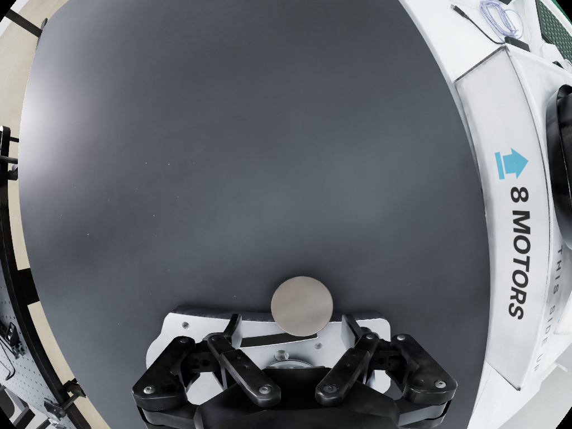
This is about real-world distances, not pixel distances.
Between the point at (109, 175) and the point at (228, 83), how far is it?
Answer:
around 18cm
Please verify whether the lens is less than 34cm from the point at (109, 175).
Answer:
yes
So how far away from us is the point at (103, 303) in this picture?
Answer:
around 23cm
